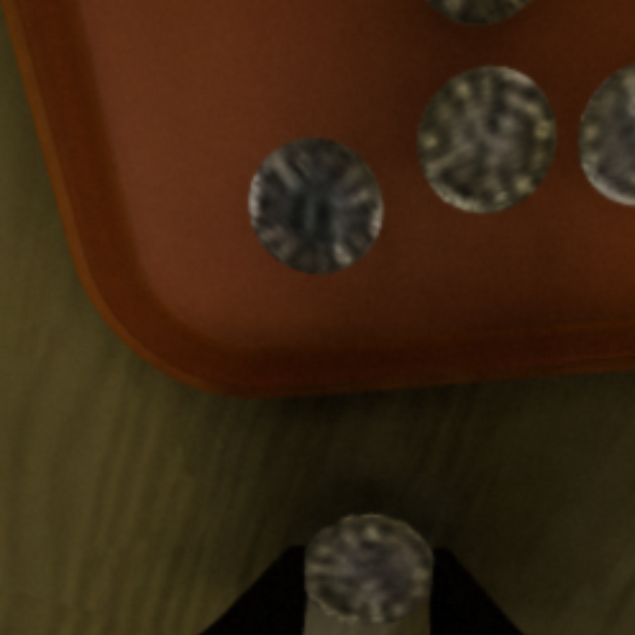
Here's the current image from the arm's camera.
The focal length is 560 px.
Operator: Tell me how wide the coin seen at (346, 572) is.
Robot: approx. 24 mm
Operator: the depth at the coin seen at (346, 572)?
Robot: approx. 106 mm
